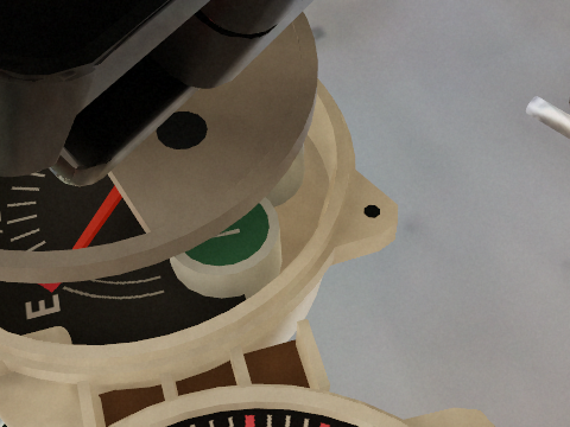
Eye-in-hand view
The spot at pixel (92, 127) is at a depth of 0.058 m.
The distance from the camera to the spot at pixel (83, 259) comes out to 0.113 m.
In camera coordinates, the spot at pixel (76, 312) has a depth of 0.146 m.
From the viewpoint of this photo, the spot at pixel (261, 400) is 0.123 m away.
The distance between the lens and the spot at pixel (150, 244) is 0.115 m.
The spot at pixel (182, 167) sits 0.124 m from the camera.
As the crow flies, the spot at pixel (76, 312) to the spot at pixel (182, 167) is 0.042 m.
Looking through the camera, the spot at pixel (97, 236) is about 0.157 m away.
